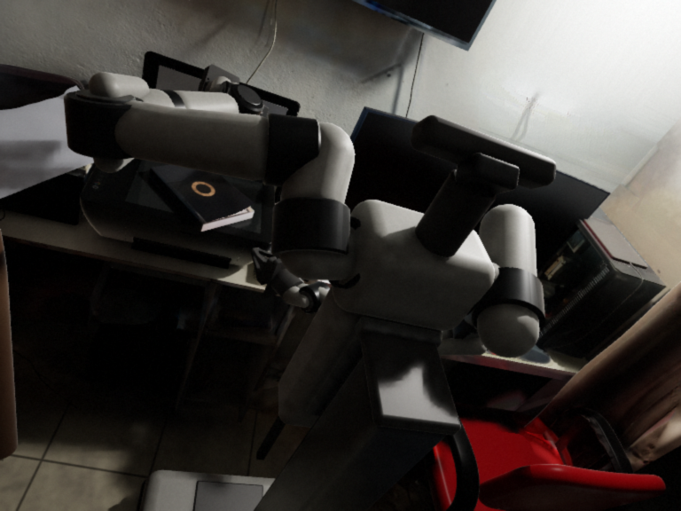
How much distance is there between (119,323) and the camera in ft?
4.77

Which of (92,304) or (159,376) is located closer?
(92,304)

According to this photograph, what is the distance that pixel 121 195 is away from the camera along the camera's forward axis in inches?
41.43

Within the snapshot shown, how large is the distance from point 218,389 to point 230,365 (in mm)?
120

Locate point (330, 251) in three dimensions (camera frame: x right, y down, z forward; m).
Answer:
(-0.012, -0.005, 0.540)

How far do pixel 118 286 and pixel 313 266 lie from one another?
124.4cm

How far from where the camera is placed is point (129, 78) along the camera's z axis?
1.913 feet

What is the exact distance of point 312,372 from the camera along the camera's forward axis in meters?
0.69

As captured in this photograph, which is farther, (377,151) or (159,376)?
(159,376)

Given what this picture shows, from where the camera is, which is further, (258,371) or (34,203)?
(258,371)

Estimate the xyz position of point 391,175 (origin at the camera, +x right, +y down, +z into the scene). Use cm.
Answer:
(13.6, -21.4, 124.9)

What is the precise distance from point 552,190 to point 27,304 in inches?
61.31

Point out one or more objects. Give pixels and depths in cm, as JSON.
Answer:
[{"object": "black book", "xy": [188, 185], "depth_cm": 112.7}]

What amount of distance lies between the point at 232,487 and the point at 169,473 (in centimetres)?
18.8

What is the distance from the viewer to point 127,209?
1.03 meters

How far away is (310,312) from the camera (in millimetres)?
942

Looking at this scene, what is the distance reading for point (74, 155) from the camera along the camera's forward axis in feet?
3.47

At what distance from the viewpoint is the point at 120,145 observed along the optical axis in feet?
1.78
